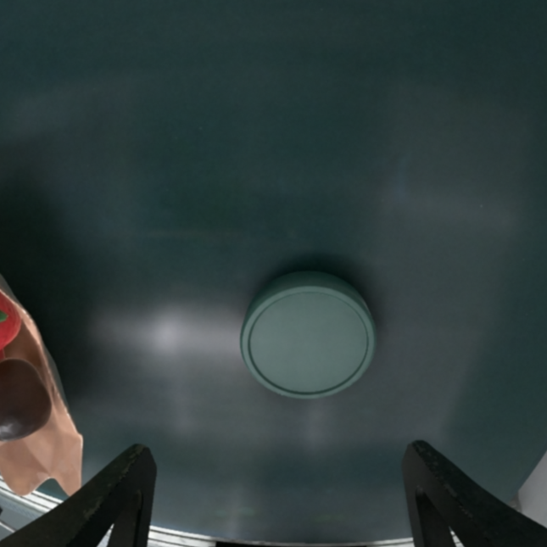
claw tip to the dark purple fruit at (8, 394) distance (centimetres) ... 19.1
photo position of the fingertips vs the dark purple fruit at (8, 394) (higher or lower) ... lower
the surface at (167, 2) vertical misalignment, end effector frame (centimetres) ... 17.3 up
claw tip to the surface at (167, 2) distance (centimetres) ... 21.6
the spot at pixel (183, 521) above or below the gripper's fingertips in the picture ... below
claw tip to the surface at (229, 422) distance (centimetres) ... 14.8
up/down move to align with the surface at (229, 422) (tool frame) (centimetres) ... 9.6 down
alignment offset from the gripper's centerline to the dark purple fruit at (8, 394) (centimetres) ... 17.6 to the left and 4.2 down
